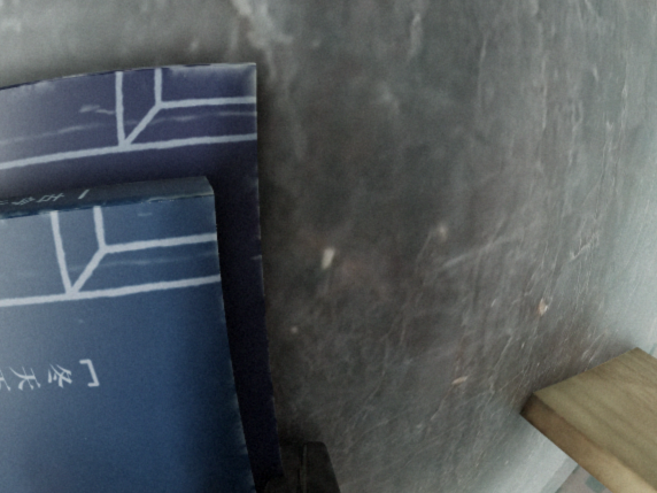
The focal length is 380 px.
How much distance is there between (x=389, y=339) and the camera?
89mm

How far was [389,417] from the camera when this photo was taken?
104 mm

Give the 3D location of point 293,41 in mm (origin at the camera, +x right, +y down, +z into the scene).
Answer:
(-6, -32, 54)

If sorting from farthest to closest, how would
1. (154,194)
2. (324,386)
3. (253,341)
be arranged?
(324,386)
(253,341)
(154,194)

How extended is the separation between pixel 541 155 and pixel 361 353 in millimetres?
70

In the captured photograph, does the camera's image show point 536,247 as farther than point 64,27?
Yes

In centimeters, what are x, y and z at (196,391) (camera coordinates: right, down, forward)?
(-1.7, 1.9, 4.5)

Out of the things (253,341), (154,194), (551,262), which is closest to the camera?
(154,194)

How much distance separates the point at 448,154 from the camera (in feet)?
0.248

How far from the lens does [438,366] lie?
103mm

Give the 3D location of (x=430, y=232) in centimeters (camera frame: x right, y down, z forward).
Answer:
(2.2, -0.3, 8.2)

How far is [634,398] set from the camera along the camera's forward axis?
156mm

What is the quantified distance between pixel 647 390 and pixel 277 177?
254mm

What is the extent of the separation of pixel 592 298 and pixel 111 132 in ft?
0.593

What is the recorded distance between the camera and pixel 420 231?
80mm

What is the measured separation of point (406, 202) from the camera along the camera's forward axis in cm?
7.6

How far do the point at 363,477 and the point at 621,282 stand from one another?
15.9 cm

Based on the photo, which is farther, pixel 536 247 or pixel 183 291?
pixel 536 247

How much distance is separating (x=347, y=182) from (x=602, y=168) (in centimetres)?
10.2

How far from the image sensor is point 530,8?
0.231 ft

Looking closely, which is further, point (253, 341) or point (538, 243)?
point (538, 243)

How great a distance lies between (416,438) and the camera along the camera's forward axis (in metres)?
0.116

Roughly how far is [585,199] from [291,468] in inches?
4.74
